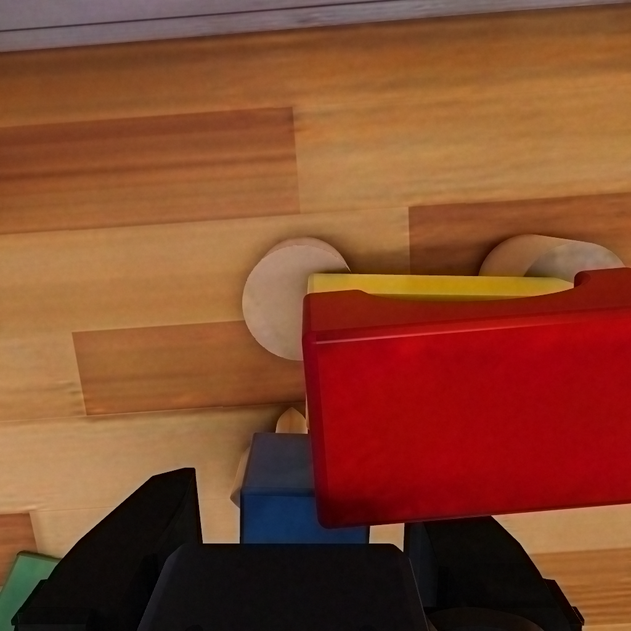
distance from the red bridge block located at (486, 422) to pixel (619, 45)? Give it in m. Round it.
Approximately 0.13 metres.

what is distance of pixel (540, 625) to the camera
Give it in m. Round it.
Roughly 0.08 metres from the viewpoint.

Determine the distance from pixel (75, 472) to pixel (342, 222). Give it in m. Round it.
Just about 0.12 metres.

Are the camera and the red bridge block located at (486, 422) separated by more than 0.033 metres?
Yes.

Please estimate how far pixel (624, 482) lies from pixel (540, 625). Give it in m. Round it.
Around 0.03 metres, point to point.

